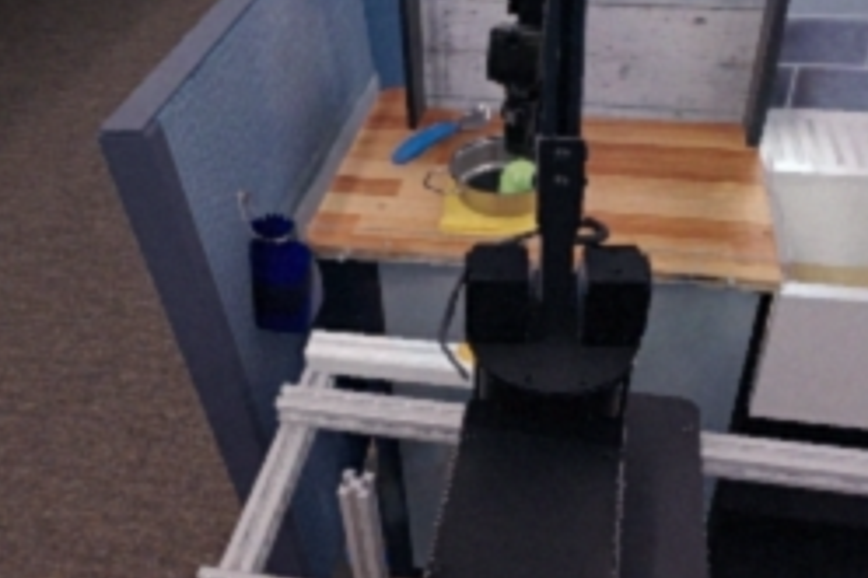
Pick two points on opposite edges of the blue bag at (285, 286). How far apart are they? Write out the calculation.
Physical size ≈ 6.2 cm
Opposite edges: (285, 259), (285, 332)
Size in the image = 332 − 259 = 73 px
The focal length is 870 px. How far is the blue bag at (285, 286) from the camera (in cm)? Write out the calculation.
Distance = focal length × physical size ÷ size in the image = 870 × 6.2 ÷ 73 = 73.9 cm
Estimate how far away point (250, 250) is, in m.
0.71
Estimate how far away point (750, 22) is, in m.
0.80
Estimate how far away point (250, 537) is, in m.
0.55
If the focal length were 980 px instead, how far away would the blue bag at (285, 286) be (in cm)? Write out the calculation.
Distance = focal length × physical size ÷ size in the image = 980 × 6.2 ÷ 73 = 83.2 cm
